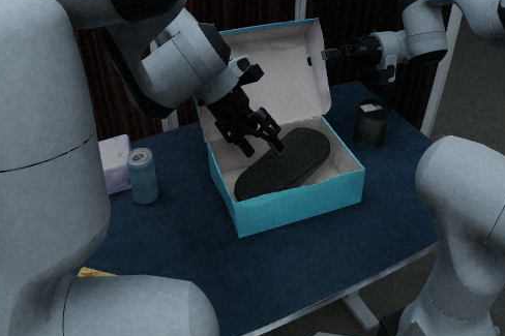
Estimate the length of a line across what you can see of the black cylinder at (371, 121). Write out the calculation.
True size ≈ 12.8 cm
Edge pixels: (366, 148), (376, 99)
Size in the image = sqrt((376 - 366)^2 + (148 - 99)^2) = 50 px
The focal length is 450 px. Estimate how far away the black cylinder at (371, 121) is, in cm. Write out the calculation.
Depth = focal length * true size / size in the image = 450 * 12.8 / 50 = 115.2 cm
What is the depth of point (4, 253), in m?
0.26
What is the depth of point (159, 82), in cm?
64.5
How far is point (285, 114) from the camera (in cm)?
102.1
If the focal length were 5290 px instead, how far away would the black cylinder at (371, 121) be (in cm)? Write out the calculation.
Depth = focal length * true size / size in the image = 5290 * 12.8 / 50 = 1354.2 cm
